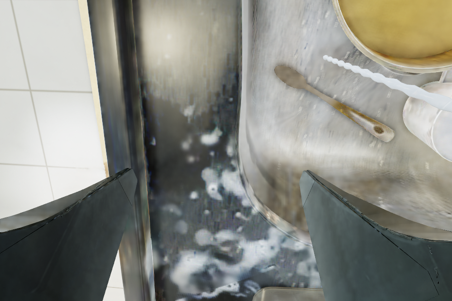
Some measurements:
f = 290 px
The gripper's remaining advance to be level with the metal spoon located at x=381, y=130 is 18.2cm.
The metal spoon is positioned to the gripper's right.
The off-center distance of pixel x=283, y=216 from the gripper centerline is 6.0cm right.
